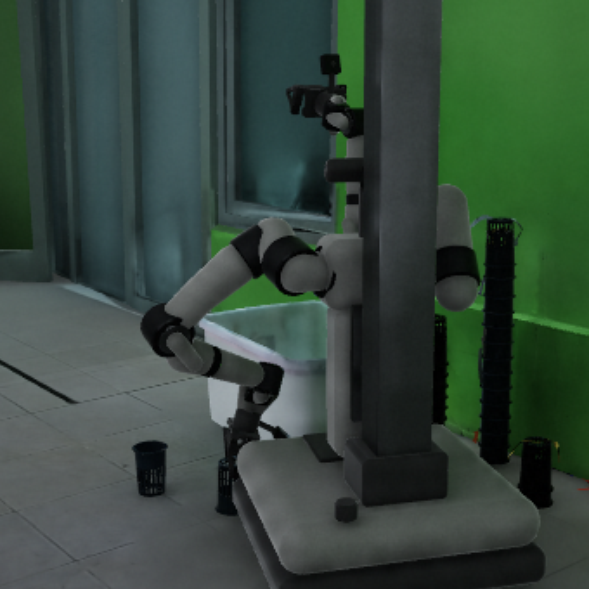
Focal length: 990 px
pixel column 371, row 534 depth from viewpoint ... 1.64 meters.
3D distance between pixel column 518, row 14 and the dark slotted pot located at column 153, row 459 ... 1.35 meters.
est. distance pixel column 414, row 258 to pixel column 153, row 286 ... 2.52 meters.
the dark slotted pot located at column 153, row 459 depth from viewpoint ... 2.22 meters.
